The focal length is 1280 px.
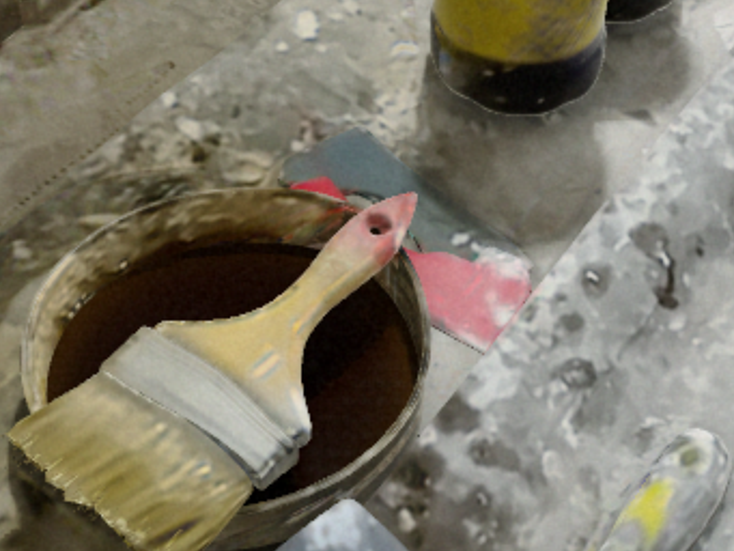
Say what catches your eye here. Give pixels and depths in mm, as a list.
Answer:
- yellow handled paintbrush (192, 448): 523 mm

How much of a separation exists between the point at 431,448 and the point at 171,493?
111mm

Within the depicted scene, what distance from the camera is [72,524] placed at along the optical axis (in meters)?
0.568

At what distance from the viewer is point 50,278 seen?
0.599 m

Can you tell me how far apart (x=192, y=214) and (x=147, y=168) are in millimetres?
85

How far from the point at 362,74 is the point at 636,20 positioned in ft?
0.579

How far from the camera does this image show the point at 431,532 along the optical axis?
532 millimetres

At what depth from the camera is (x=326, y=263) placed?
1.922ft

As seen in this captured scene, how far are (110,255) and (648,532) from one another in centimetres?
28.3

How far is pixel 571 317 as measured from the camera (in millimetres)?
601

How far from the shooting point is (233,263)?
644mm

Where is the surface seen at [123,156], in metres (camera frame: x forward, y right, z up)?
(0.717, -0.133, 0.066)

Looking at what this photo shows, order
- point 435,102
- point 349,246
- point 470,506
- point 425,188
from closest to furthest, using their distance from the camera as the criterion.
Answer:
point 470,506, point 349,246, point 425,188, point 435,102

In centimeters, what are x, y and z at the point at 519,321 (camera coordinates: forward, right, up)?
(59.5, 7.1, -2.2)

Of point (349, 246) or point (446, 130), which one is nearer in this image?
point (349, 246)

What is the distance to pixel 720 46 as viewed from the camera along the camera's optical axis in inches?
30.66

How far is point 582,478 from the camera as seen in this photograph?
56.7 centimetres

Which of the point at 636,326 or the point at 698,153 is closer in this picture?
the point at 636,326
